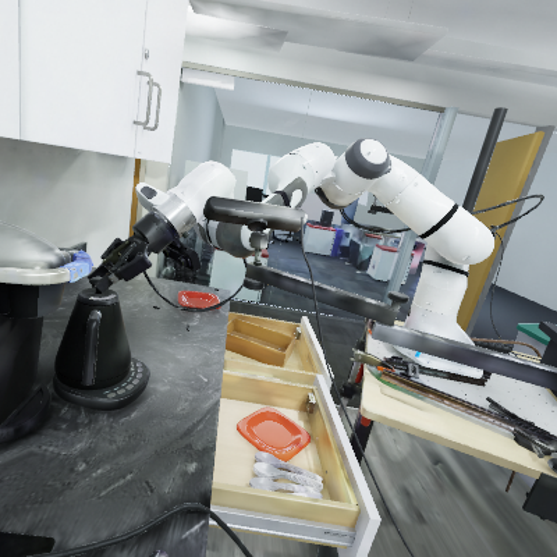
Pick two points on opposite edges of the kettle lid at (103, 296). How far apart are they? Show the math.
Real size ≈ 7.2 cm
Edge pixels: (78, 294), (118, 298)
Size in the image = √((118 − 78)² + (298 − 294)²) = 40 px
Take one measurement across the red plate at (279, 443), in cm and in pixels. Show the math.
Real size ≈ 15.4 cm
Edge pixels: (248, 415), (298, 452)
Size in the image = √((298 − 248)² + (452 − 415)²) = 62 px
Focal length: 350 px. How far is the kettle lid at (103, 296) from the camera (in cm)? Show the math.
Distance = focal length × real size ÷ size in the image = 350 × 7.2 ÷ 40 = 63.0 cm
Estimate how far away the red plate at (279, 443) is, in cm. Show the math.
Distance = focal length × real size ÷ size in the image = 350 × 15.4 ÷ 62 = 86.9 cm
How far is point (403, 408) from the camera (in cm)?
78.4
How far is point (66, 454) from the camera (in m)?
0.54
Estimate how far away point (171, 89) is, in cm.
110.4
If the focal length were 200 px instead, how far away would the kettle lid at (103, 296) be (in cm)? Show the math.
Distance = focal length × real size ÷ size in the image = 200 × 7.2 ÷ 40 = 36.0 cm
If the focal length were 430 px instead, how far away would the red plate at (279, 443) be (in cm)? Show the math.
Distance = focal length × real size ÷ size in the image = 430 × 15.4 ÷ 62 = 106.8 cm
